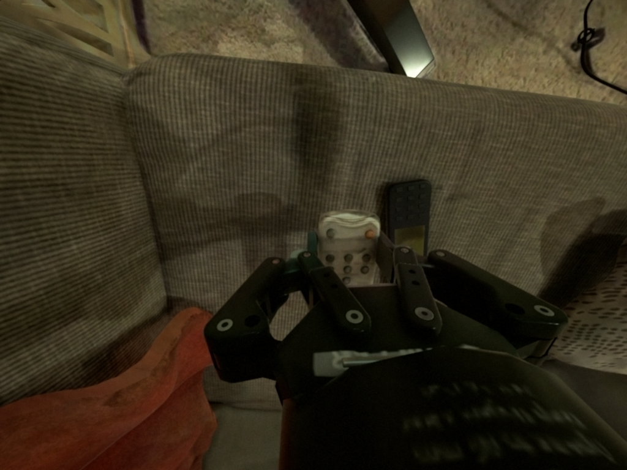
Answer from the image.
[request] Find the depth of the point at (207, 190). [centimetres] Tell me briefly.
[reply] About 26.0 centimetres from the camera.
[request] distance from camera to the point at (586, 325)? [centimetres] Answer in a sentence.
[reply] The depth is 29.1 centimetres.
[request] Tell me the distance from the viewpoint to the point at (399, 237). [centimetres] Tell me briefly.
[reply] 26.9 centimetres, roughly.
